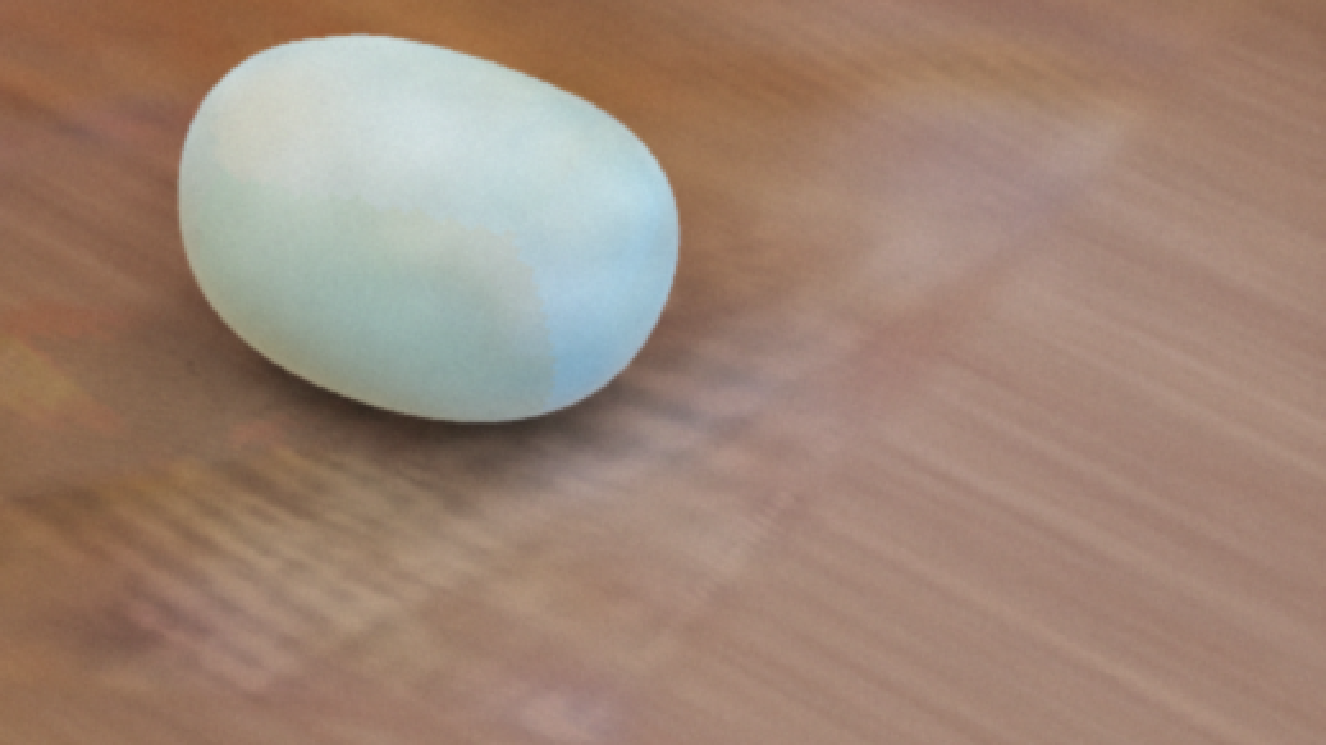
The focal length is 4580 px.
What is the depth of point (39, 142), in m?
0.541
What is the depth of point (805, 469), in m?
0.489
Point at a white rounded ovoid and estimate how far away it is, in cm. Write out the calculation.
Position in the image: (364, 262)
Opposite edges: (184, 151), (662, 310)
Apparent size = √((662 - 184)² + (310 - 151)²) = 504 px
Actual size ≈ 5.4 cm
Depth = focal length · actual size / apparent size = 4580 · 5.4 / 504 = 49.1 cm
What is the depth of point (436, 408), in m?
0.485
